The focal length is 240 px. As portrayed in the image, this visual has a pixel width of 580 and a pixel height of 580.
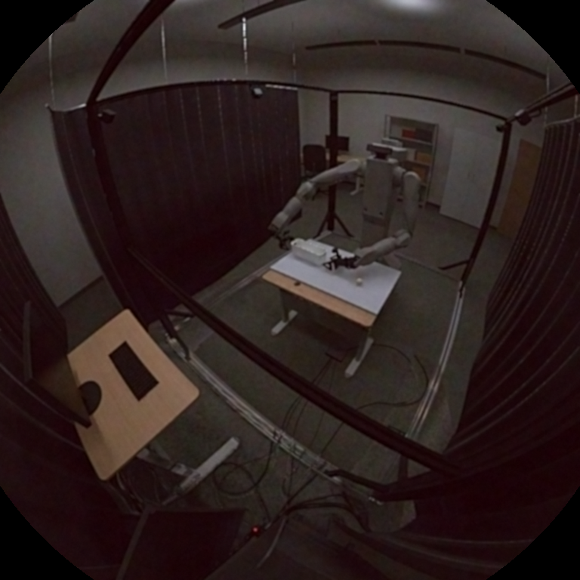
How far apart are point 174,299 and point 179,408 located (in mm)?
1673

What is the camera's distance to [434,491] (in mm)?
473

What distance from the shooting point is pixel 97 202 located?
1.303 m

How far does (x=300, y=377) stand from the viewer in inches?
26.21

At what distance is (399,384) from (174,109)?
2.793m

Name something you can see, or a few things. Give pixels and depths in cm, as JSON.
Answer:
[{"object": "long white bin", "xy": [308, 254], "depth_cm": 168.9}]

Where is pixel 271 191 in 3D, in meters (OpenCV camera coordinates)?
(-0.241, -1.285, 2.961)

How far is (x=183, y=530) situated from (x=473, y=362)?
2258 mm

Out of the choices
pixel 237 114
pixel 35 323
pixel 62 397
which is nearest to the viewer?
pixel 62 397

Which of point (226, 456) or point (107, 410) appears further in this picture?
point (226, 456)

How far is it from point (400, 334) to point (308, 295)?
1.030 meters

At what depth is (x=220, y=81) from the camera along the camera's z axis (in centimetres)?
125.4

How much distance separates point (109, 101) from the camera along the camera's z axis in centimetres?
81.7

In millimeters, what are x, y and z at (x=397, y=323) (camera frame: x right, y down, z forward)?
(979, 306, 2033)

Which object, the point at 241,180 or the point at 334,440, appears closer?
the point at 334,440

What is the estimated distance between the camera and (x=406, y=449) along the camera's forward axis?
0.470 m

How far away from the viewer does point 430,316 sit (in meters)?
2.070

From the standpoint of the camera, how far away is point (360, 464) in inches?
46.09
